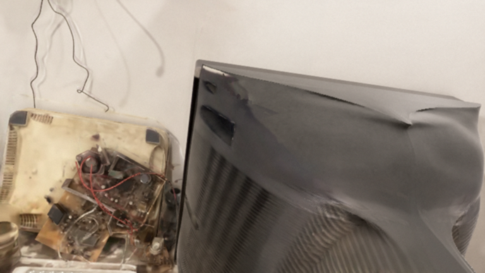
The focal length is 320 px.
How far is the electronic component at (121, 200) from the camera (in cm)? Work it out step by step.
True size ≈ 25.7 cm
Edge pixels: (92, 259), (140, 163)
Size in the image = √((140 − 92)² + (259 − 163)²) = 107 px
Distance from the camera = focal length × true size / size in the image = 320 × 25.7 / 107 = 76.9 cm
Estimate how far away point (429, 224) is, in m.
0.449
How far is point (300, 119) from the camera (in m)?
0.502
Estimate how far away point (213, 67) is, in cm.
59.1
